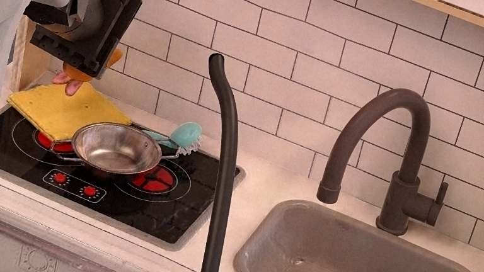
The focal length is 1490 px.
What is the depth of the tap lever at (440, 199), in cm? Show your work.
True size: about 5.2 cm
Opposite edges: (430, 225), (447, 182)
Apparent size = sqrt((447 - 430)^2 + (225 - 182)^2) = 46 px
Depth = focal length * true size / apparent size = 1490 * 5.2 / 46 = 168.4 cm
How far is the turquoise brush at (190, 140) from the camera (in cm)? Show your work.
True size: about 3.5 cm
Opposite edges: (180, 125), (197, 150)
Apparent size = sqrt((197 - 180)^2 + (150 - 125)^2) = 30 px
Depth = focal length * true size / apparent size = 1490 * 3.5 / 30 = 173.8 cm
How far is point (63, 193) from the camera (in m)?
1.58
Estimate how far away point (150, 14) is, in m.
1.71
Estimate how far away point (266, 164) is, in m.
1.72
